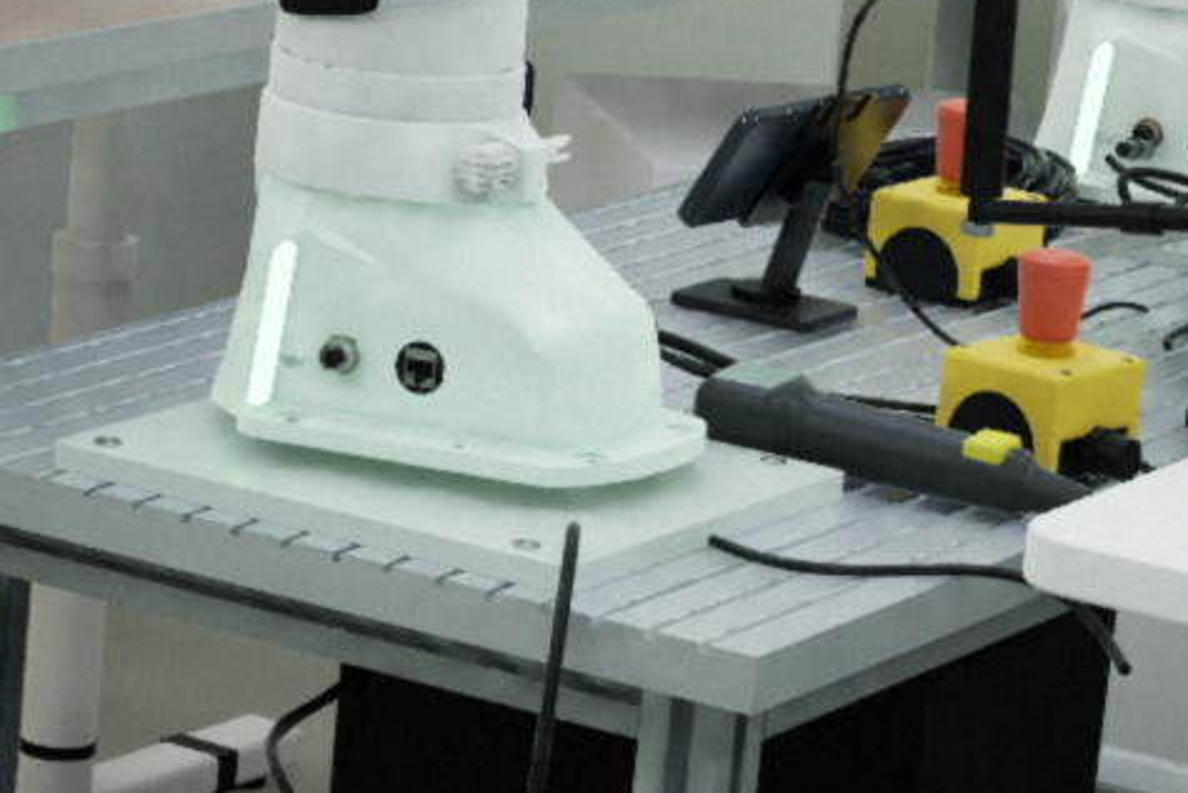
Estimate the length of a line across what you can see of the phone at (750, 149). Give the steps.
Real span ≈ 7.7 cm
Opposite edges: (698, 227), (783, 102)
Apparent span = √((783 − 698)² + (227 − 102)²) = 151 px
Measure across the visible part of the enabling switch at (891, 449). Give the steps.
Real span ≈ 3.4 cm
Opposite edges: (881, 487), (901, 415)
Apparent span = √((901 − 881)² + (487 − 415)²) = 75 px
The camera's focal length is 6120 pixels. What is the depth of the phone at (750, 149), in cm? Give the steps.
Distance = focal length × real span ÷ apparent span = 6120 × 7.7 ÷ 151 = 312.1 cm
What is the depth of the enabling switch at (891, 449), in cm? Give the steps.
Distance = focal length × real span ÷ apparent span = 6120 × 3.4 ÷ 75 = 277.4 cm
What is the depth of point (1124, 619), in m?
4.80
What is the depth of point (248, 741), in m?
4.59
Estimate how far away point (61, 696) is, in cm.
438.0
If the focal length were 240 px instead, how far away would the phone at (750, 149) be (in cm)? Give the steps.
Distance = focal length × real span ÷ apparent span = 240 × 7.7 ÷ 151 = 12.2 cm
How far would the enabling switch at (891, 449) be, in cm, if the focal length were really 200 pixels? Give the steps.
Distance = focal length × real span ÷ apparent span = 200 × 3.4 ÷ 75 = 9.1 cm
